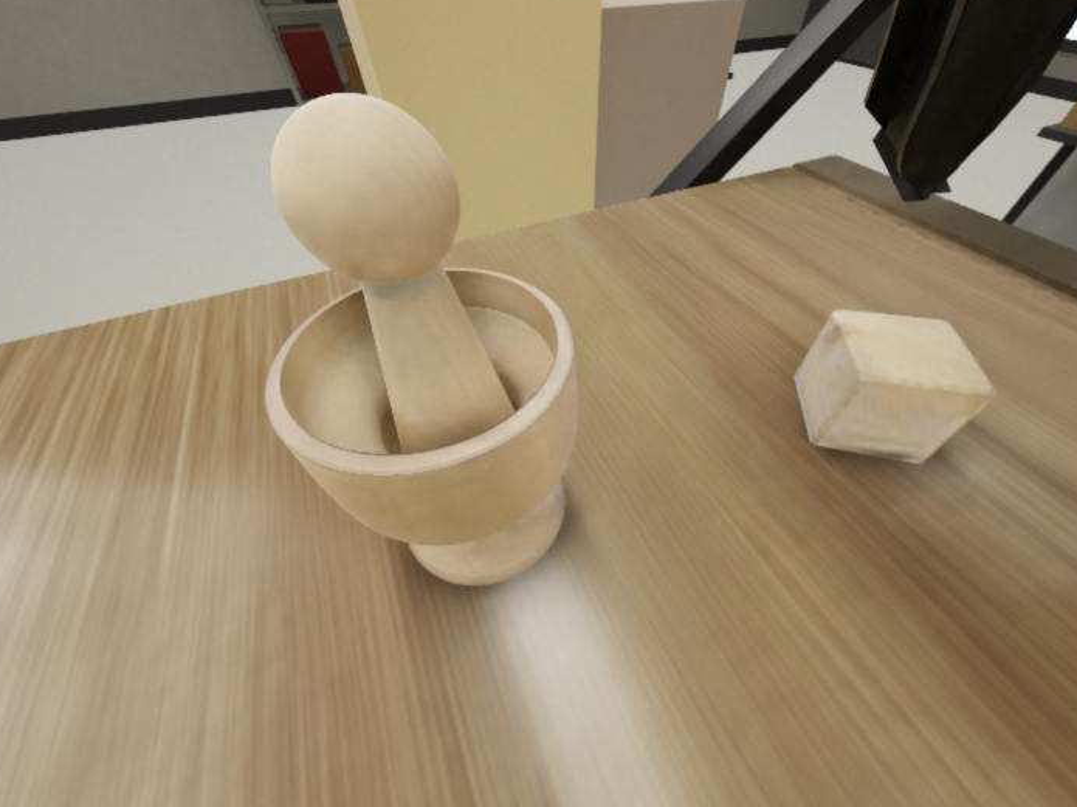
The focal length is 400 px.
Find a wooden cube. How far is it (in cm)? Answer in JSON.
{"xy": [921, 391], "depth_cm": 9.8}
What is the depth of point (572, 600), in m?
0.093
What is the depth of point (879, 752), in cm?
7.6
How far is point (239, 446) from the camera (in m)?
0.121
